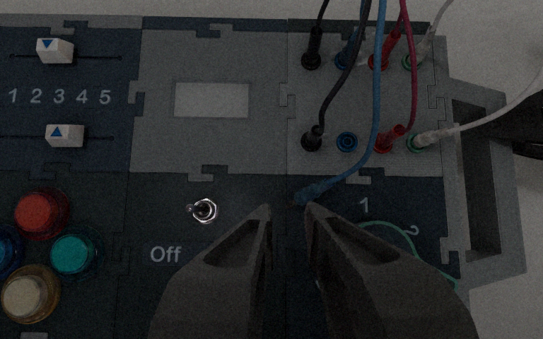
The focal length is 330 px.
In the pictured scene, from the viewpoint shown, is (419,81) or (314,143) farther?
(419,81)

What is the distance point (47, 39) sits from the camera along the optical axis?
0.673 feet

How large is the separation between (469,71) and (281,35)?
0.206 m

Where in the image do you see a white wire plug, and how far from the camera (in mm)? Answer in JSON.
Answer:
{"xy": [421, 49], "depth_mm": 204}

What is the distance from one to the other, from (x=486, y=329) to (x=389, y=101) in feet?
0.706

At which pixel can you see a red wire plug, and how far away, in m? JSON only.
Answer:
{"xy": [386, 135], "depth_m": 0.193}

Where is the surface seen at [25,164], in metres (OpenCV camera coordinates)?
(-0.156, -0.003, 0.207)

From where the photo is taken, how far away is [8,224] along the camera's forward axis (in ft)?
0.656

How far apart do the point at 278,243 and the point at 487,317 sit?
0.691 ft

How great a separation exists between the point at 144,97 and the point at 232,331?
0.186 metres

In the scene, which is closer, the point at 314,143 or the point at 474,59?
the point at 314,143

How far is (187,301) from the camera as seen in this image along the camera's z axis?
7.2 cm

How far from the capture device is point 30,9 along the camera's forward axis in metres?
0.323

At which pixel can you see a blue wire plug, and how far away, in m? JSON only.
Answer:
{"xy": [323, 186], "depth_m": 0.173}

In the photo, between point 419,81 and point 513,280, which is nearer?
point 419,81

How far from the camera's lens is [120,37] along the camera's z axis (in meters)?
0.223

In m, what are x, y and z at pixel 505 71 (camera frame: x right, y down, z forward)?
(0.227, -0.095, 0.317)

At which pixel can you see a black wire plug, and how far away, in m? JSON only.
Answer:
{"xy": [314, 50], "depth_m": 0.202}

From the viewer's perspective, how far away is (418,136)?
20.3 centimetres

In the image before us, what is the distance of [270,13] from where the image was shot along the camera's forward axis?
32.5 cm

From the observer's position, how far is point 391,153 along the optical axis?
21.1 centimetres
